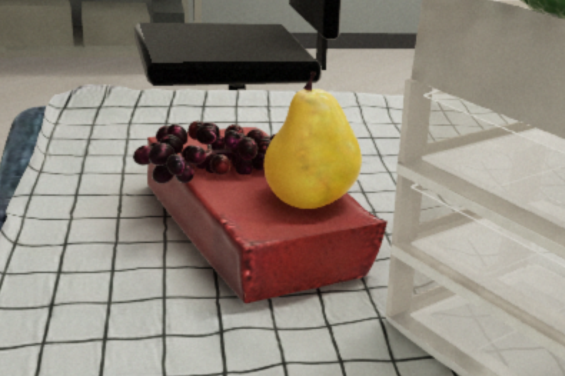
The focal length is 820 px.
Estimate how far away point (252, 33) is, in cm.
234.3
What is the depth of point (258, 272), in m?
0.606
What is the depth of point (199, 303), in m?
0.606
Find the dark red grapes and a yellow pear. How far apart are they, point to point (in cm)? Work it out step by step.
Dark red grapes: pixel (162, 152), depth ≈ 65.5 cm
Yellow pear: pixel (298, 153), depth ≈ 63.0 cm
Difference across the image ≈ 11.1 cm
Depth difference = 65.5 - 63.0 = 2.5 cm
Distance = sqrt(difference across the image^2 + depth difference^2) = sqrt(11.1^2 + 2.5^2) = 11.4 cm
